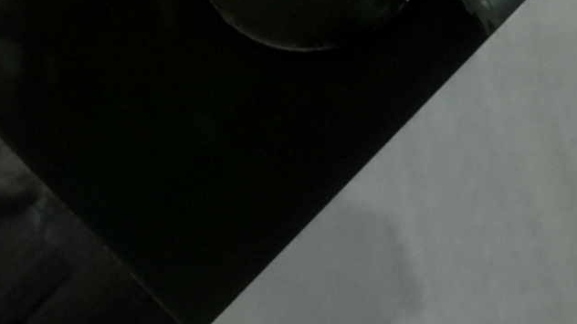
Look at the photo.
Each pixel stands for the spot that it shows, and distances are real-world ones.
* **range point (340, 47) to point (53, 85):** 8.7 centimetres.
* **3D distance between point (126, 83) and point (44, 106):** 2.6 centimetres.
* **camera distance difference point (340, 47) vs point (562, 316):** 8.3 centimetres.
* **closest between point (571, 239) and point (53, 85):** Point (571, 239).
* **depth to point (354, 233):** 27.2 centimetres.
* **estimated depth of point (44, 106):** 35.4 centimetres.
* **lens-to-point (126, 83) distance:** 35.1 centimetres.
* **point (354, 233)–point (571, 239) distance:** 4.9 centimetres.
